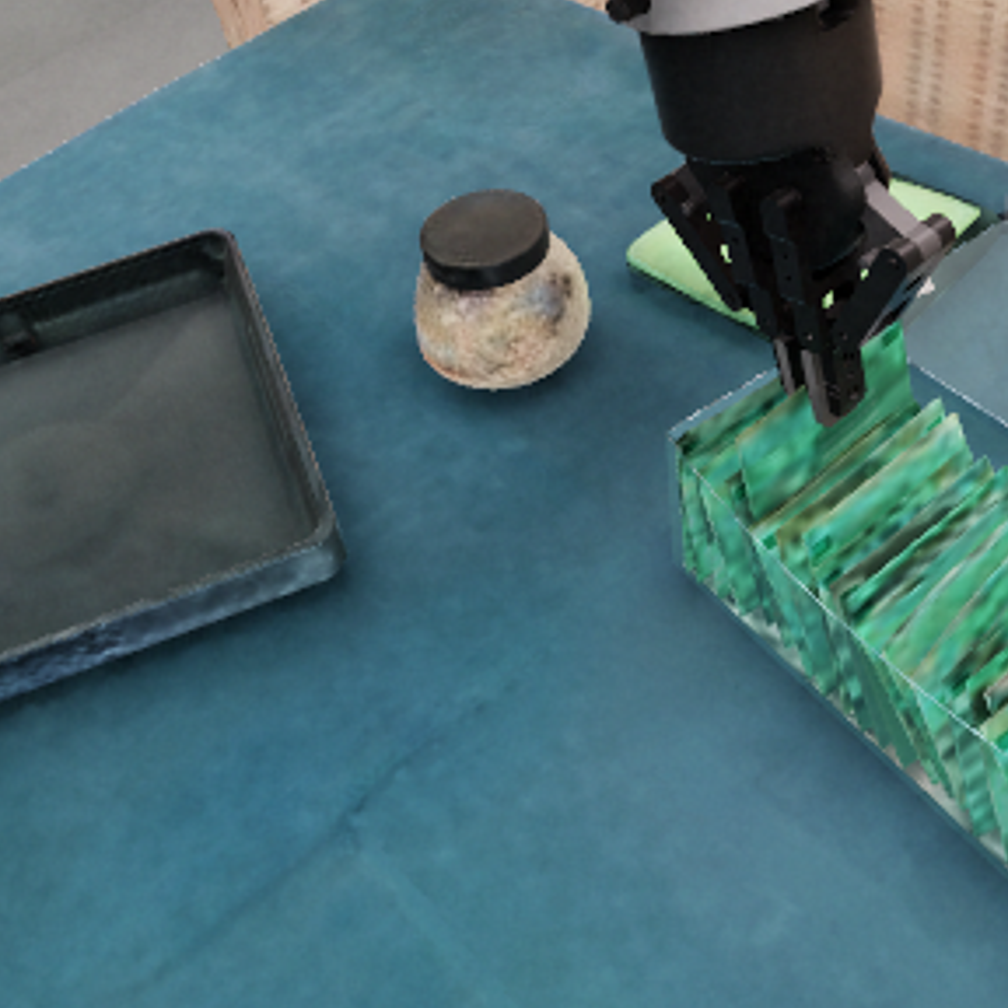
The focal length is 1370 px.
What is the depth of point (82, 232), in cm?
89.9
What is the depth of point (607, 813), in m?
0.540
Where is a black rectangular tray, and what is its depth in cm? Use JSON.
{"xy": [29, 526], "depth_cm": 70.7}
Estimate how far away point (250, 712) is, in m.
0.604
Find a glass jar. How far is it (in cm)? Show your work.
Location: (474, 330)
Opposite edges: (417, 336), (587, 299)
Size in the image = sqrt((587 - 417)^2 + (336 - 299)^2) = 174 px
Physical size: about 8.9 cm
Distance from the camera = focal length * physical size / size in the image = 1370 * 8.9 / 174 = 70.1 cm
